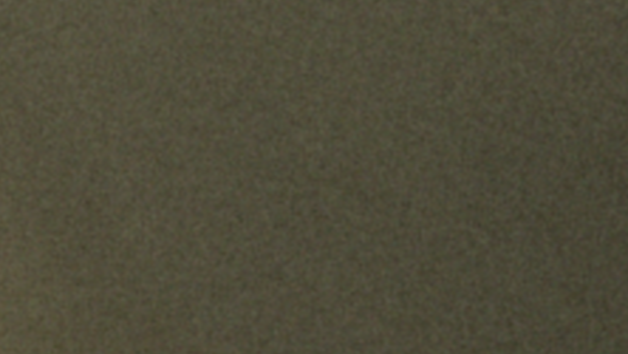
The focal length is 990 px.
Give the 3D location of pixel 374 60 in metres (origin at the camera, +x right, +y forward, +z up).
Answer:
(0.006, 0.093, 0.011)

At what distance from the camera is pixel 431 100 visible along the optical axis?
0.091 m

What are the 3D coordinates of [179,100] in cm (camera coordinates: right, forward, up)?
(-1.5, 11.1, 0.9)

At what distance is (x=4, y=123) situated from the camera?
5.29 inches

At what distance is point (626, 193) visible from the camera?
8.4 cm

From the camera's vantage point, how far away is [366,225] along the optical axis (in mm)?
103

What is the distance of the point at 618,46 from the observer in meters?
0.078

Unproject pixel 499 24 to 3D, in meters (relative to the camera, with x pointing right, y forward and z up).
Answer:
(0.016, 0.083, 0.013)

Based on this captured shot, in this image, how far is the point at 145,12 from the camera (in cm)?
10.8

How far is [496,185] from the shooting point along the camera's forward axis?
9.1 centimetres

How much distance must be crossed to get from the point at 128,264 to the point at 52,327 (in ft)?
0.087

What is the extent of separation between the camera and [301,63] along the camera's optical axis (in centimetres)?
9.8

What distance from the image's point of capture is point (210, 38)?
0.104 meters

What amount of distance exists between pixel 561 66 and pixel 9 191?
0.088m
